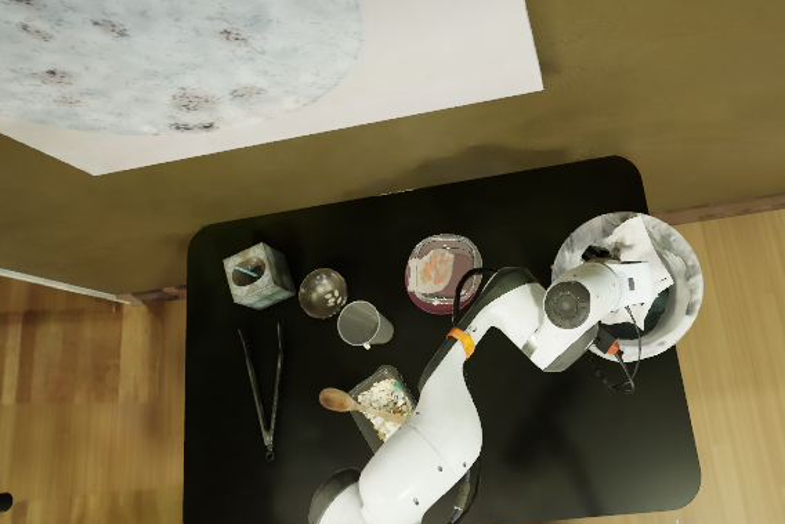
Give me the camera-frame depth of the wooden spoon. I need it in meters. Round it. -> That's 1.6 metres.
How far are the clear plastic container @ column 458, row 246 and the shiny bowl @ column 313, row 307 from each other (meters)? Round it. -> Straight line: 0.4 metres.
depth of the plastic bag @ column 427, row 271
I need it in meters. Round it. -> I'd estimate 1.6 metres.
